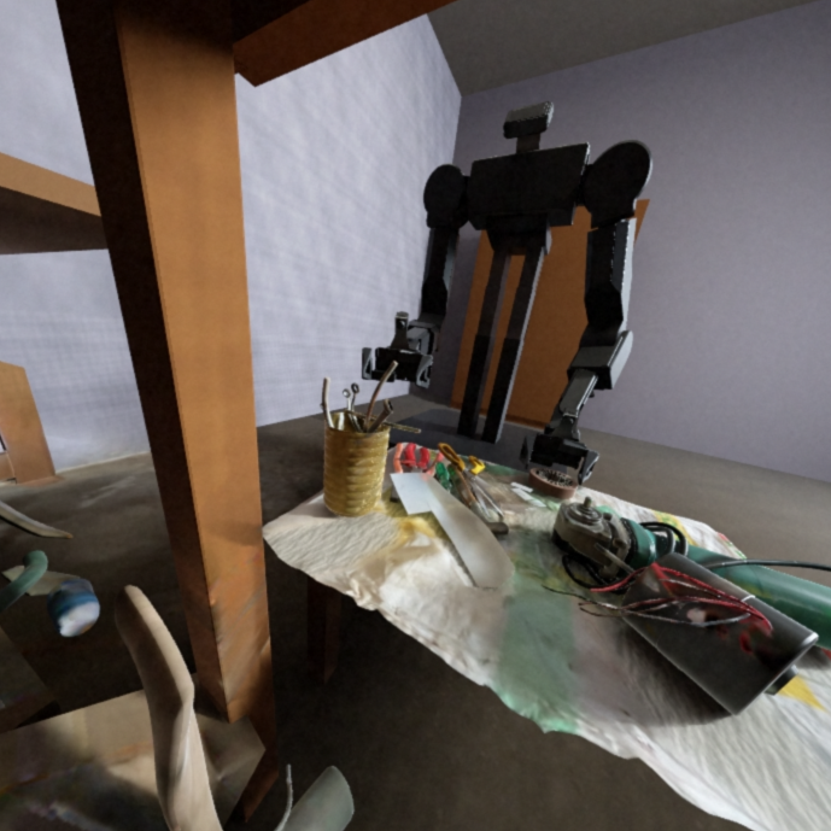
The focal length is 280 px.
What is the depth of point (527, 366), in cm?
217.2
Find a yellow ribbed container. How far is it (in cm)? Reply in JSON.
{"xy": [357, 479], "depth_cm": 38.1}
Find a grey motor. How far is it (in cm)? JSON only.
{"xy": [730, 677], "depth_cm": 21.1}
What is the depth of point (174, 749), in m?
0.131
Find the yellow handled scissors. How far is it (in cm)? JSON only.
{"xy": [477, 490], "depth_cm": 51.2}
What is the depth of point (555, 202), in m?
0.647
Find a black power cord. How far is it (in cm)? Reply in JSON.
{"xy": [795, 563], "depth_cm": 32.1}
